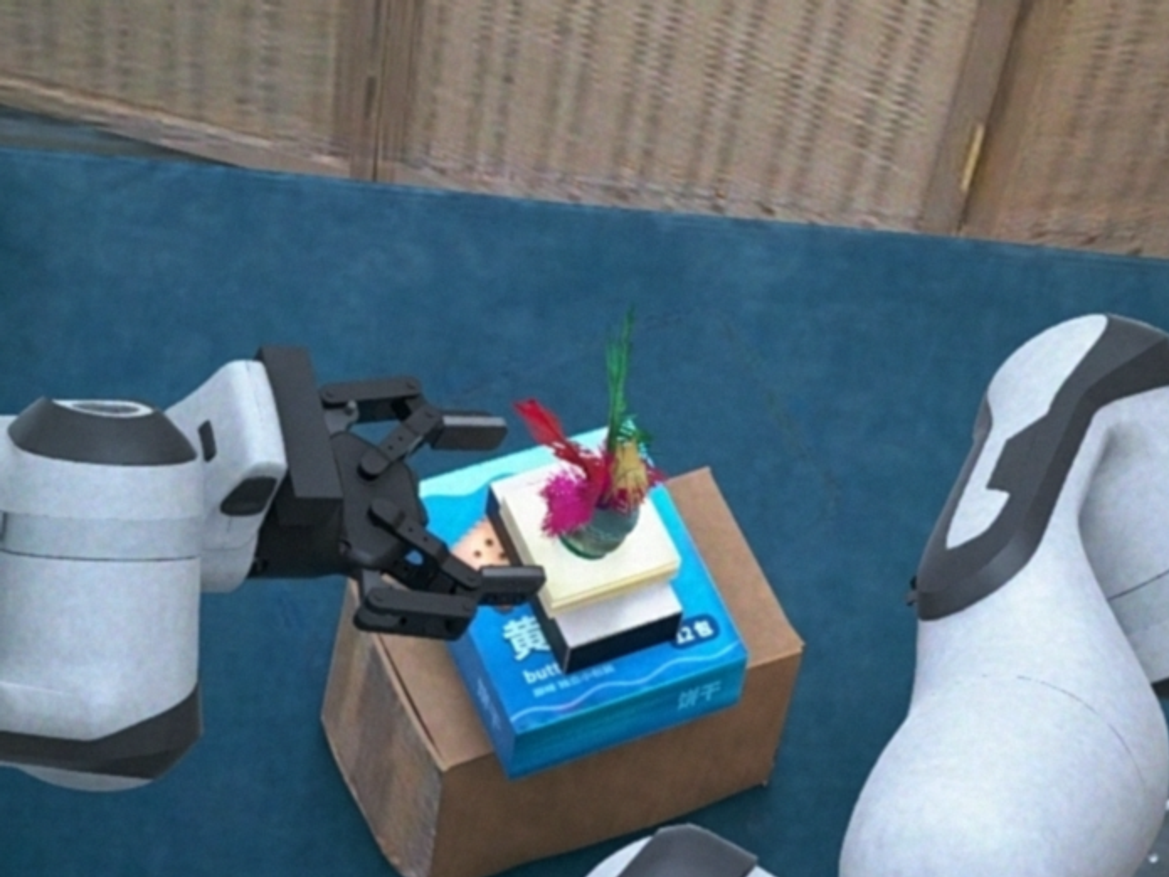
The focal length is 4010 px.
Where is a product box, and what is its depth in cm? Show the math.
Location: (569, 643)
Edges: (544, 637), (676, 594)
Apparent size = √((676 - 544)² + (637 - 594)²) = 139 px
True size ≈ 7.4 cm
Depth = focal length · true size / apparent size = 4010 · 7.4 / 139 = 213.5 cm
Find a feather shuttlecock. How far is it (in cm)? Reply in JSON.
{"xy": [604, 522], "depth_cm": 210.7}
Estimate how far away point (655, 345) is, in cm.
252.0
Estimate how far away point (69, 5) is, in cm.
331.6
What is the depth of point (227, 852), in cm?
229.8
